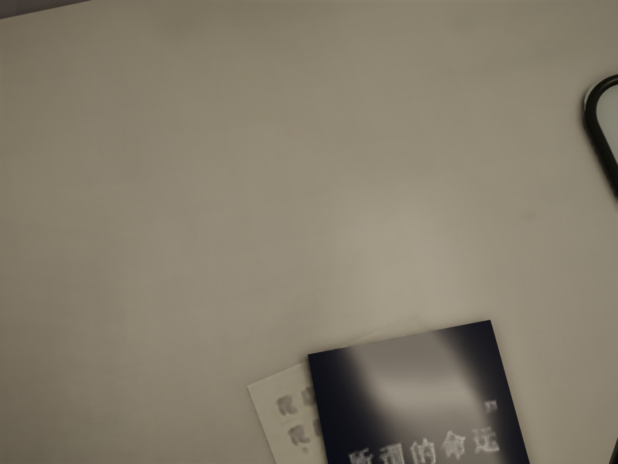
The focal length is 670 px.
At what distance from the camera does the spot at pixel (227, 147) appear?
a) 368mm
b) 167mm
Answer: a
Distance of the spot at pixel (540, 223) from the lens?
a) 353mm
b) 523mm
c) 774mm
d) 238mm
Answer: a
For this image, determine the depth of the spot at pixel (27, 335).
a) 154mm
b) 338mm
c) 70mm
Answer: b
Depth estimate for the spot at pixel (394, 111), please.
a) 609mm
b) 373mm
Answer: b
How far is the spot at pixel (167, 173) from me, looking through this camera?
a) 181mm
b) 363mm
c) 730mm
Answer: b
From the camera, how far is the spot at pixel (329, 308)?
a) 194mm
b) 341mm
Answer: b
how far is the spot at pixel (540, 223) from the spot at pixel (394, 111) in real life
a) 99mm
b) 218mm
c) 147mm
Answer: a
